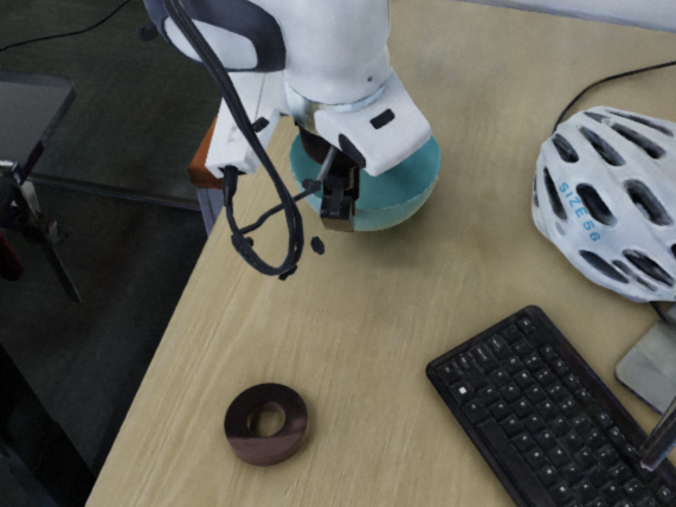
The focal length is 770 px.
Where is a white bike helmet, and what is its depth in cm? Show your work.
Location: (594, 188)
Edges: (632, 112), (632, 300)
Size in the image = 300 - 112 = 188 px
Actual size ≈ 21.6 cm
Distance from the camera = focal length · actual size / size in the image = 770 · 21.6 / 188 = 88.5 cm
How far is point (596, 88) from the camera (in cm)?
109.2
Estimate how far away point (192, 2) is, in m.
0.530
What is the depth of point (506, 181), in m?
0.956
